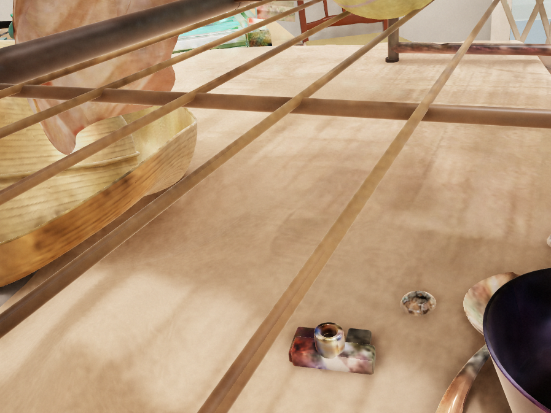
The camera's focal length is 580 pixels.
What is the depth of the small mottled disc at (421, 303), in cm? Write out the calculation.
Real size ≈ 1.7 cm
Edges: (400, 303), (435, 303)
Size in the image = 435 − 400 = 35 px
Distance from the camera = focal length × real size / size in the image = 580 × 1.7 / 35 = 28.2 cm
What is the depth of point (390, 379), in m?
0.244
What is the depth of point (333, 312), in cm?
28.7
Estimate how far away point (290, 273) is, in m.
0.315
